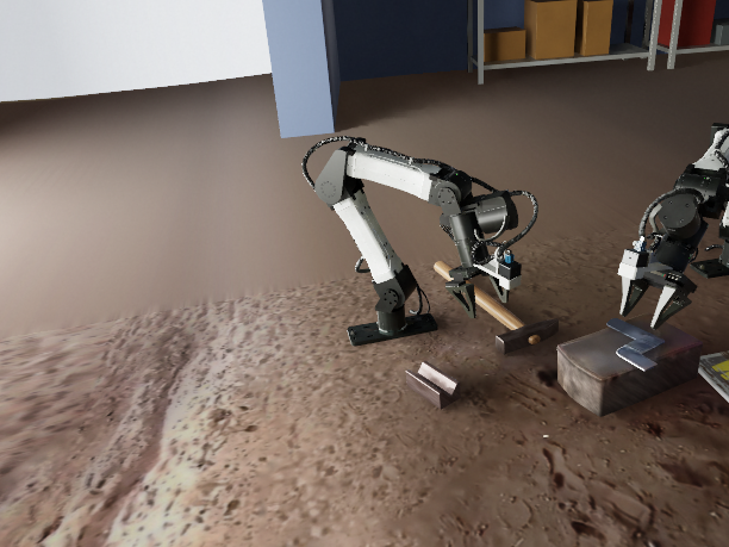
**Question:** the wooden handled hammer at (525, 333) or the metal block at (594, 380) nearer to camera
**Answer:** Closer: the metal block

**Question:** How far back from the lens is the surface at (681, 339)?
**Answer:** It's roughly 118.3cm from the lens.

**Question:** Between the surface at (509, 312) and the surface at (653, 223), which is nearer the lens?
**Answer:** It's the surface at (653, 223).

